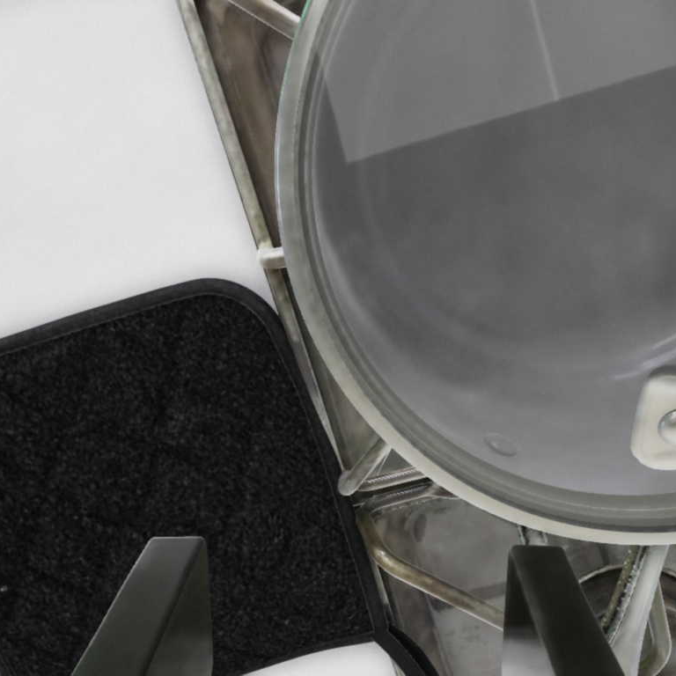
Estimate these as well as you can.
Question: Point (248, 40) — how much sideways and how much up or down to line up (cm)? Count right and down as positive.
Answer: [-4, -10]

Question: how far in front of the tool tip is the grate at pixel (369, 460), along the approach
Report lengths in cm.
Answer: 17

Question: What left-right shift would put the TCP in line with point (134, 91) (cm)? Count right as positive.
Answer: -8

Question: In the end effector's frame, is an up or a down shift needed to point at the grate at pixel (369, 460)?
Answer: down

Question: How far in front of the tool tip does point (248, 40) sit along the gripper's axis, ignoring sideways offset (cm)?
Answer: 21

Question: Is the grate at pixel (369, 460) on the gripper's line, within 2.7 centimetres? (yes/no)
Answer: no

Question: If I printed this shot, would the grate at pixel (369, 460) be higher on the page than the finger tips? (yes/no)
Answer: yes

